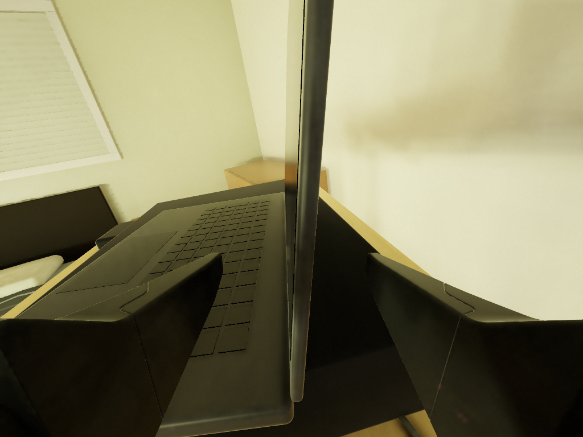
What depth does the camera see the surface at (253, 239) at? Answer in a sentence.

The z-distance from the camera to the surface at (253, 239) is 249mm.

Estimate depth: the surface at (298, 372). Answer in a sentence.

In this image, the depth of the surface at (298, 372) is roughly 88mm.

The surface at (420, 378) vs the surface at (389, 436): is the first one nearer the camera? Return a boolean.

true

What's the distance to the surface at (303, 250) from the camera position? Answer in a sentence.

In camera coordinates, the surface at (303, 250) has a depth of 66mm.

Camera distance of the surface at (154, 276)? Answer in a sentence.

Looking through the camera, the surface at (154, 276) is about 208mm away.

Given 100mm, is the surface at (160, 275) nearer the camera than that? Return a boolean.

false

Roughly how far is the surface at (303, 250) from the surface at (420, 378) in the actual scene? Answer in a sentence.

The surface at (420, 378) lies at a distance from the surface at (303, 250) of about 53mm.

